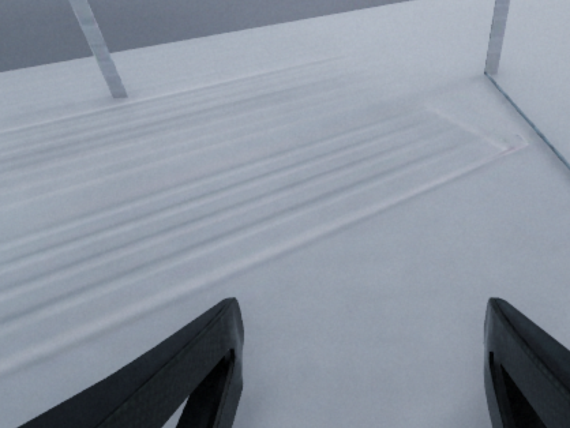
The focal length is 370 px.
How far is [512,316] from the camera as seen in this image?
7.6 centimetres

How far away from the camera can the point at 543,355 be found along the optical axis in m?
0.061

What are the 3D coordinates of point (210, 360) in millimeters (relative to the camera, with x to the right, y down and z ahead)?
(-13, 29, 87)

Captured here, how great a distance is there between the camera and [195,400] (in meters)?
0.094

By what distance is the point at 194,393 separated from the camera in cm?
9.5

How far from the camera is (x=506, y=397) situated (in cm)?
7.7

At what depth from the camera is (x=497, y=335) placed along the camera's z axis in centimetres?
7.7

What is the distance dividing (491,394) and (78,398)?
0.260 feet

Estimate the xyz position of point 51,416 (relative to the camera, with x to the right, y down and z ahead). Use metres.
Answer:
(-0.030, 0.027, 0.064)

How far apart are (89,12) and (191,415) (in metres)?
0.313

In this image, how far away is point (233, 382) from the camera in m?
0.097

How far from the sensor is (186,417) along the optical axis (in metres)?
0.093

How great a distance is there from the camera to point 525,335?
0.068 m

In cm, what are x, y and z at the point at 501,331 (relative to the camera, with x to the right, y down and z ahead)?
(4.8, 2.5, 7.5)
